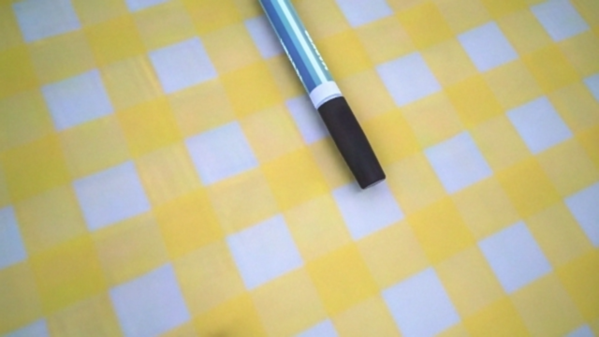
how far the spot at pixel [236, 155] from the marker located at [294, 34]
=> Somewhere around 7.0 cm.
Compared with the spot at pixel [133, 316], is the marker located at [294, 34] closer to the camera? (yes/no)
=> no
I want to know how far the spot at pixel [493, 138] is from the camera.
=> It's roughly 22.6 cm from the lens.
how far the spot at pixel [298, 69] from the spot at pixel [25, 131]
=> It comes to 13.8 cm.
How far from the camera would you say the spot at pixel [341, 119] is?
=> That's 20.3 cm.
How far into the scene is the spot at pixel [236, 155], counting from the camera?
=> 20.9 cm, roughly.
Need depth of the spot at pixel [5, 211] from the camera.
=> Depth: 19.1 cm.
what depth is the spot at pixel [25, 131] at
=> Roughly 20.3 cm.
